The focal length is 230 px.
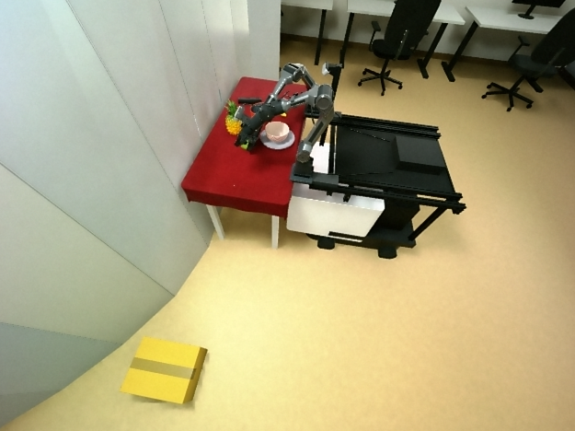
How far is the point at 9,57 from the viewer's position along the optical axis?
1.780 ft

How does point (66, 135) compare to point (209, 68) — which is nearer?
point (66, 135)

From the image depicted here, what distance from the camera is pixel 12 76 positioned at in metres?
0.557

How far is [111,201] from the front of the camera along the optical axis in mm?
925

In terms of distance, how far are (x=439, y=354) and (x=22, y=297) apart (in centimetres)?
216.2

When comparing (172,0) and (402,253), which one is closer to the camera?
(172,0)

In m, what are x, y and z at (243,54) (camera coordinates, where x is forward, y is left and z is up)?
(1.950, 0.370, 1.344)

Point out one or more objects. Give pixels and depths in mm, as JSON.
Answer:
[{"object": "pink bowl", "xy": [271, 131], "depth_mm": 1497}]

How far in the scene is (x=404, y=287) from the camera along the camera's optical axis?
5.864 feet

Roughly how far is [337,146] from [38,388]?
208.3cm

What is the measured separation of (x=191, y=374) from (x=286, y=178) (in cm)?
119.0

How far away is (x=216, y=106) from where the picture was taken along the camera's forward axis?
1.614 metres

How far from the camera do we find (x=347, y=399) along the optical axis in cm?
139.5

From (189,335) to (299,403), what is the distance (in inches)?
31.31

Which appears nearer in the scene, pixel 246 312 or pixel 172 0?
pixel 172 0

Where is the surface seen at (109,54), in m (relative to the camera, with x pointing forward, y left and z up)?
(0.748, 0.574, 0.519)

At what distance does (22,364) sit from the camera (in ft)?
3.284

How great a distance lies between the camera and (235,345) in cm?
151.2
